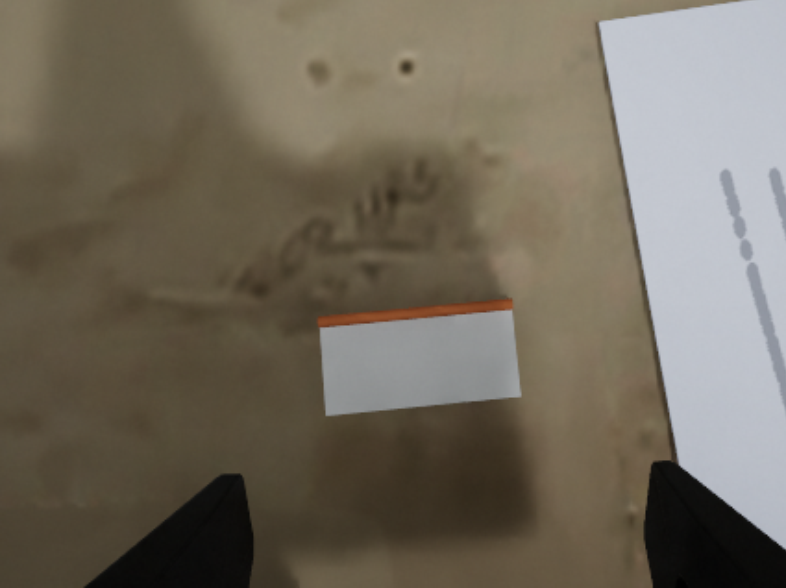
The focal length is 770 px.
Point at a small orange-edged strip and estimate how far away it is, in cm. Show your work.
Location: (372, 379)
Edges: (321, 366), (515, 347)
Span in pixels = √((515 - 321)² + (366 - 347)²) = 195 px
Real span ≈ 4.0 cm
Distance = focal length × real span / span in pixels = 770 × 4.0 / 195 = 15.8 cm
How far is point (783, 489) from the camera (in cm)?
15.6
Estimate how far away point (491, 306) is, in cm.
15.9
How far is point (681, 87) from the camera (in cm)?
16.8
